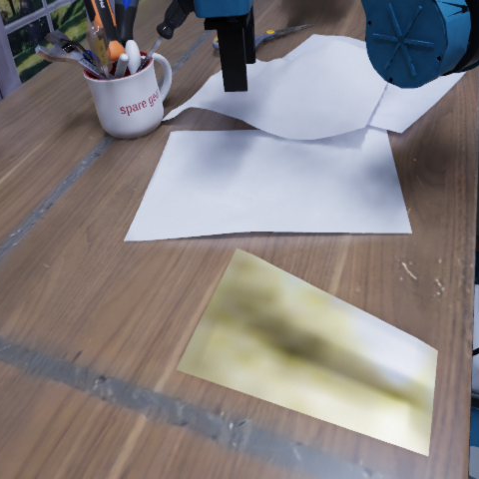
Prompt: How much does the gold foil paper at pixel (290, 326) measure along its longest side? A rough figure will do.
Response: 0.19 meters.

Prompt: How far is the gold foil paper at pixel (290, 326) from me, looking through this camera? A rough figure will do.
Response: 0.39 meters.

